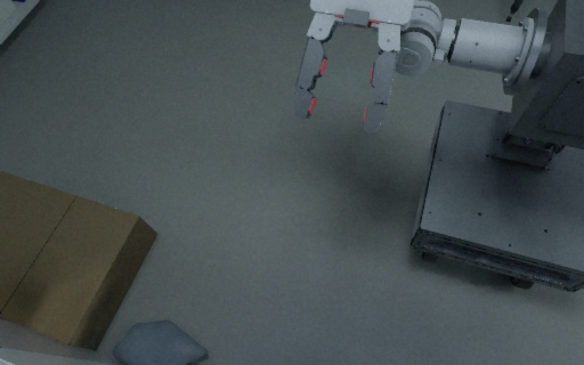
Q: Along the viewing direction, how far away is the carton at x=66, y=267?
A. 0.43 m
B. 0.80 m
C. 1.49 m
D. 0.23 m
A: C.
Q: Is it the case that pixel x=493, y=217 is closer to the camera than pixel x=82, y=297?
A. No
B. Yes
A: B.
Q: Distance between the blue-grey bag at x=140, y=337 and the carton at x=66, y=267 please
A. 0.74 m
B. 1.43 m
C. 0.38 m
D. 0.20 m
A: C.
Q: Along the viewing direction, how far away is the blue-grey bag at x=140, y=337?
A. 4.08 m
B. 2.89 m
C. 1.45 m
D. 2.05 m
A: C.
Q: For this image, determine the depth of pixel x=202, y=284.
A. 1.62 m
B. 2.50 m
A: A.
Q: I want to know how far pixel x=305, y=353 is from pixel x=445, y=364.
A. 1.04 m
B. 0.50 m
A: B.
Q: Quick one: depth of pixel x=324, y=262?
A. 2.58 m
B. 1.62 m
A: B.
